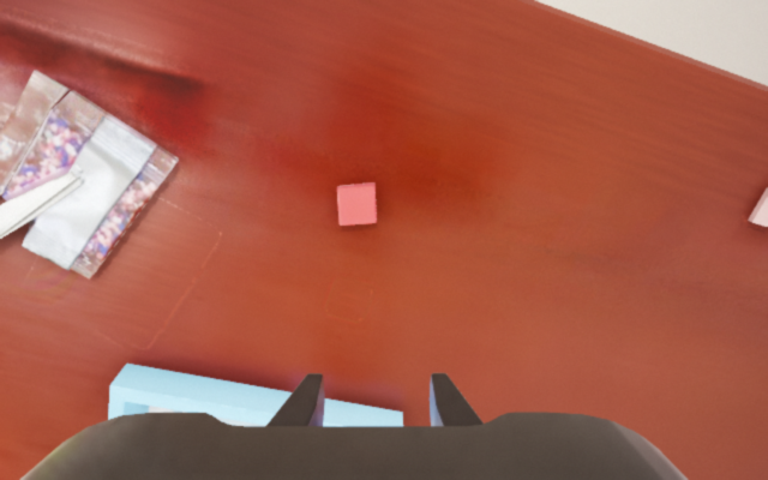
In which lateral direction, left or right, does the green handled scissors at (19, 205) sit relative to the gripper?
left
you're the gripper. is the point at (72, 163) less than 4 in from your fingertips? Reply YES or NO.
NO
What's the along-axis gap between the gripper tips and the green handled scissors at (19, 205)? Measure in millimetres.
about 94 mm
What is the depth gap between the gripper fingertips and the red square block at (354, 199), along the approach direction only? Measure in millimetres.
about 102 mm
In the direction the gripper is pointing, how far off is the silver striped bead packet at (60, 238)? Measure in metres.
about 0.096 m
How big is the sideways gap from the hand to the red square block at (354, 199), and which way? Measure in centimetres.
left by 1.1 cm
